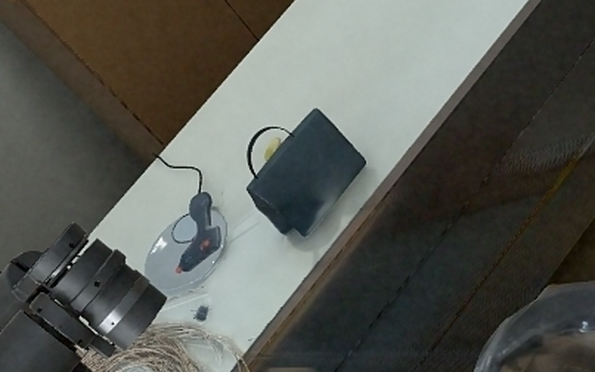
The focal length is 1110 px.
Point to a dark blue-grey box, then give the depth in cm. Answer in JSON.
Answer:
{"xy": [316, 182], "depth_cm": 198.6}

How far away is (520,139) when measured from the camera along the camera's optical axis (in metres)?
2.16

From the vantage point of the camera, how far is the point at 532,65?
6.985 feet

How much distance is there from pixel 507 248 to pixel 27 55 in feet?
5.49

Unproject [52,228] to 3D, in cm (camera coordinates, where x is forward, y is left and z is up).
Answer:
(347.5, 74.8, -13.0)

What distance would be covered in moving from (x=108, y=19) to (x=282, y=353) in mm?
1254

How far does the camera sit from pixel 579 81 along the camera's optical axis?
2.22 metres

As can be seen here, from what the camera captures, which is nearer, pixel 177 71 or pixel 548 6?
pixel 548 6

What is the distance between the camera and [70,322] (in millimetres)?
1321

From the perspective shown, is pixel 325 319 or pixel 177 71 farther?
pixel 177 71

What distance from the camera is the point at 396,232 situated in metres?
2.04

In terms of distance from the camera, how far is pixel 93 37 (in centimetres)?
287.3

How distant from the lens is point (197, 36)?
304.3 cm

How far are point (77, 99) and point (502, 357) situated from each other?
1847mm

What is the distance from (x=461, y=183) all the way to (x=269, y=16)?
1221 millimetres

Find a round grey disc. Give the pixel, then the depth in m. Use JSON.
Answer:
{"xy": [167, 253], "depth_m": 2.203}

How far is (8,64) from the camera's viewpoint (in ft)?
10.69

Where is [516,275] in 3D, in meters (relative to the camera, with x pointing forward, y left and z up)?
(2.270, -0.453, -0.186)
